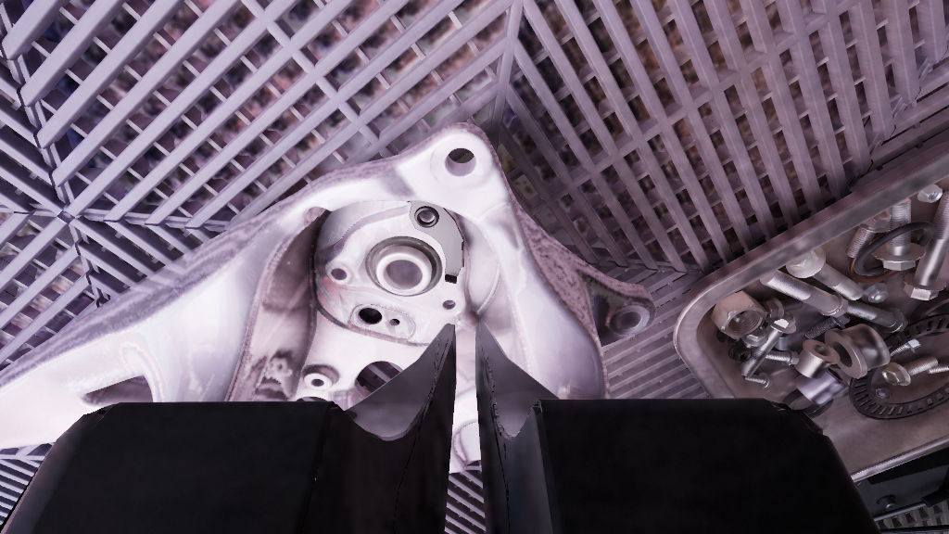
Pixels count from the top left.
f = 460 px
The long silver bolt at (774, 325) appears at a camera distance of 279 mm.
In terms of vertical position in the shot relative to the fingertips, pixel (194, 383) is further down.
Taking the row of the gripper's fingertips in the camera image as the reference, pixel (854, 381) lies below it.
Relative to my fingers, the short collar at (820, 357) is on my right.
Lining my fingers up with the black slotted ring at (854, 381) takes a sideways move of 264 mm to the right.
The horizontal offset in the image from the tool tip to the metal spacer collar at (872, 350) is 244 mm to the right.
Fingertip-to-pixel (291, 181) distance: 128 mm.
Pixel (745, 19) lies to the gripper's right.
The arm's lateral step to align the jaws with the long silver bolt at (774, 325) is 185 mm to the right.
